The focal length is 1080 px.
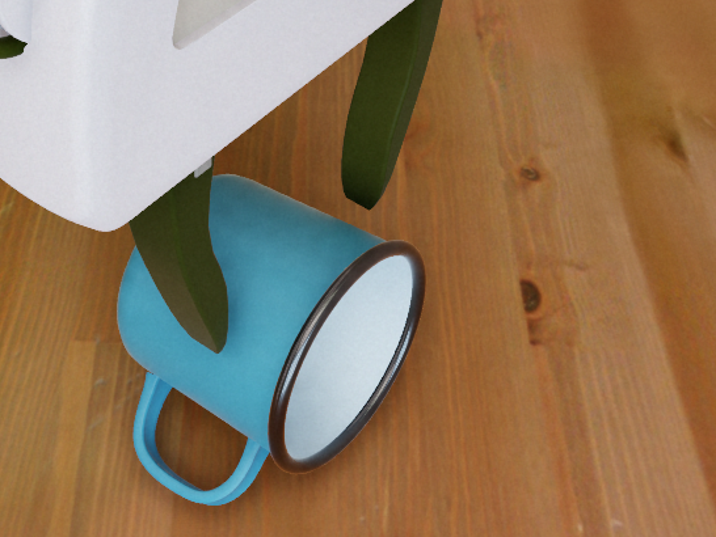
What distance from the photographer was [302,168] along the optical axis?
0.51m

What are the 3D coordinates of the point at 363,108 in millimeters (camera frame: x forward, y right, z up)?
(373, 2, 55)

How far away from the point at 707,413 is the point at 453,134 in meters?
0.19

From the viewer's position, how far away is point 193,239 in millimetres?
289

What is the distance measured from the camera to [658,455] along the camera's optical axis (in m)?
0.41

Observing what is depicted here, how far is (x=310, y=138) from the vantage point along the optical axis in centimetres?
52.5

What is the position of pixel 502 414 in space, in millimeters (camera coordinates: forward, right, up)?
(422, 57, -57)

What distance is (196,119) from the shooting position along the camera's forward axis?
0.802 ft

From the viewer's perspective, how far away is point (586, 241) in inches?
19.32

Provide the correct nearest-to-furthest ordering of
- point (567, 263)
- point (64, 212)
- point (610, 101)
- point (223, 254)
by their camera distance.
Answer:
point (64, 212) < point (223, 254) < point (567, 263) < point (610, 101)

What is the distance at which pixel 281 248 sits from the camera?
35.6 centimetres

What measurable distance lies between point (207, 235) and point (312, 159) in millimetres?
225

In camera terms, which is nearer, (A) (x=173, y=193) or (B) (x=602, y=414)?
(A) (x=173, y=193)

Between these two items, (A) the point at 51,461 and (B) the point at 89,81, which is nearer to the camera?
(B) the point at 89,81

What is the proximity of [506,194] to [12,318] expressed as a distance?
0.747 feet

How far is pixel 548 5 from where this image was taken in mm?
620

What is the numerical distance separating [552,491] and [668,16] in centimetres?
33.6

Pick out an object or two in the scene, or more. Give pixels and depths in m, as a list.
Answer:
- blue mug (329, 338): 0.424 m
